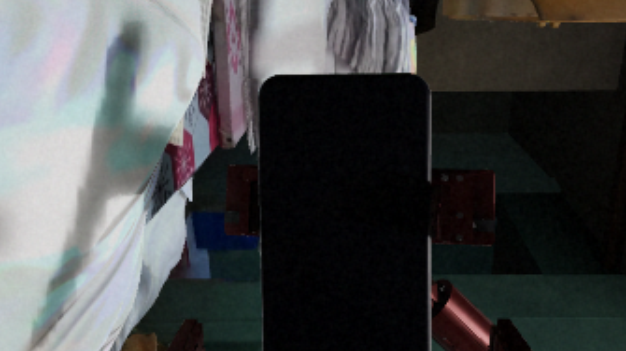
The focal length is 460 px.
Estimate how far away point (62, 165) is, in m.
0.195
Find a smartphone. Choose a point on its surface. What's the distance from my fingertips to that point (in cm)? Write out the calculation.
Where the fingertips would meet: at (347, 349), depth ~ 15.1 cm
Smartphone: at (376, 320), depth ~ 19.3 cm
Ahead = object depth - fingertip depth = 19.3 - 15.1 = 4.2 cm
Right of the fingertips ~ 1.4 cm
Down from the fingertips ~ 0.6 cm
Straight-line distance = sqrt(ahead**2 + right**2 + down**2) = sqrt(4.2**2 + 1.4**2 + 0.6**2) = 4.5 cm
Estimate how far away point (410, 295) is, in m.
0.192
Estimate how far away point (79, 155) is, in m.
0.201
